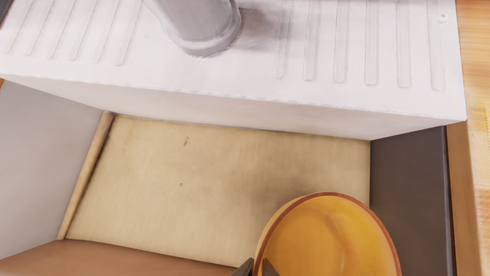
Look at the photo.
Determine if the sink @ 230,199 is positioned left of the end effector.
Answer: Yes.
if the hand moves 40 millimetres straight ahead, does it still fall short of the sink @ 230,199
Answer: Yes.
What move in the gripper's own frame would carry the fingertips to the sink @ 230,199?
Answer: 35 millimetres left, then 22 millimetres down, then 87 millimetres forward.
